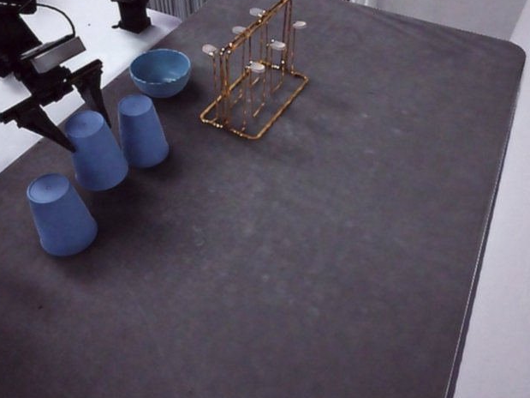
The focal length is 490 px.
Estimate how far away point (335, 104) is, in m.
1.005
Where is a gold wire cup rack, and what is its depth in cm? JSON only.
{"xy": [213, 50], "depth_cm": 86.8}
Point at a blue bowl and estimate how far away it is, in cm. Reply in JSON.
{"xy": [169, 73], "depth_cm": 103.4}
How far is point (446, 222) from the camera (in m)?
0.800
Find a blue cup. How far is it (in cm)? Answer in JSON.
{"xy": [90, 143], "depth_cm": 71.7}
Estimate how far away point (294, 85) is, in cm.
104.4
